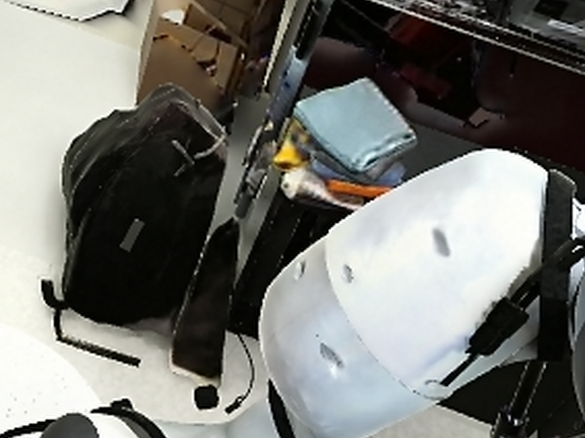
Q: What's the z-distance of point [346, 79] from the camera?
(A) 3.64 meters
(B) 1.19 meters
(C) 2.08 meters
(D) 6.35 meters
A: C
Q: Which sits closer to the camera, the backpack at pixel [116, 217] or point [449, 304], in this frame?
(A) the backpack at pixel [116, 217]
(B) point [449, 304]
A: B
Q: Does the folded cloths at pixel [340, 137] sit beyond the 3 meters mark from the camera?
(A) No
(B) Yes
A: A
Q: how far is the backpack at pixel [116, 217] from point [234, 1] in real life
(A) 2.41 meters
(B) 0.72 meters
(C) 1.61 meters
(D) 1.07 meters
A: B
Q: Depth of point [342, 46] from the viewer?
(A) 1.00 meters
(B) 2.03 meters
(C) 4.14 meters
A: B
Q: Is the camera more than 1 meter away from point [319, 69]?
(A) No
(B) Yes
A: B
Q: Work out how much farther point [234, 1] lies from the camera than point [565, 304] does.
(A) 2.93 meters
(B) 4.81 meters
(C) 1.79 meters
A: C
